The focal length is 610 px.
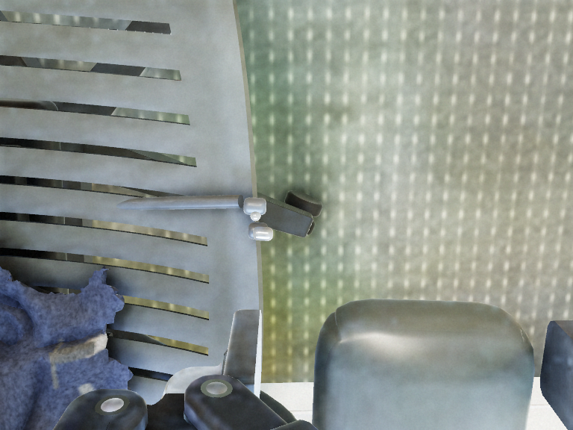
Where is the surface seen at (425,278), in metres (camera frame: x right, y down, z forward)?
(0.195, 0.089, 0.850)

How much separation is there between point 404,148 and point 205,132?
0.49 metres

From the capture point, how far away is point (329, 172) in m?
0.80

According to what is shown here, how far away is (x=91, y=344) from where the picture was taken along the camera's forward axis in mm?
382

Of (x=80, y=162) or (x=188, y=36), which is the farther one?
(x=80, y=162)

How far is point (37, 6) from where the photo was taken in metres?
0.35

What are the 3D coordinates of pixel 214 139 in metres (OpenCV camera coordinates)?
(-0.042, -0.044, 0.357)

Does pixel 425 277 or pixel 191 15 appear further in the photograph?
pixel 425 277

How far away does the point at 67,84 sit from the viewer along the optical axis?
0.36 m

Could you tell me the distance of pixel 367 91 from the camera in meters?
0.78

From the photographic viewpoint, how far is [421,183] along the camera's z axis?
0.81 m

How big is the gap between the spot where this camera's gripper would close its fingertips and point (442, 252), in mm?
695

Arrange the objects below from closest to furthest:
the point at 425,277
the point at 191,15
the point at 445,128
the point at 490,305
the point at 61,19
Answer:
the point at 490,305
the point at 191,15
the point at 61,19
the point at 445,128
the point at 425,277

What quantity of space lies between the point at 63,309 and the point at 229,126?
162 millimetres

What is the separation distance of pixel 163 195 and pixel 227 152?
0.34m

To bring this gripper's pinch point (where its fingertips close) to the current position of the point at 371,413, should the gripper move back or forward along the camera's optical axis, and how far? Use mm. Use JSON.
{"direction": "back", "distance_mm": 25}

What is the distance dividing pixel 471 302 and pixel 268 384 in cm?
63.5

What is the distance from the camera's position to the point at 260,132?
30.91 inches

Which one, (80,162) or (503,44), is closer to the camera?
(80,162)

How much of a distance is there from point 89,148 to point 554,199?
0.60 m

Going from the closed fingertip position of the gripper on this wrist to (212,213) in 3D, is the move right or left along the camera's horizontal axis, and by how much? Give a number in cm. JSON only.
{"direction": "left", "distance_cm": 7.7}

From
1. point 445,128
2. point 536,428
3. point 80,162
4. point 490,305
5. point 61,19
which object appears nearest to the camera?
point 490,305

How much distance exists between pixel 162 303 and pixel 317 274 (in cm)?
21.9

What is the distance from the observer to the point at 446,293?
0.86m

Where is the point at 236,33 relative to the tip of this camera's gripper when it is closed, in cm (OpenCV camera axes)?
(-5.8, -13.3, 16.3)

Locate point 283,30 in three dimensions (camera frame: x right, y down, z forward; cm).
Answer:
(-0.4, -22.8, 75.3)

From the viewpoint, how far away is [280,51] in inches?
29.89
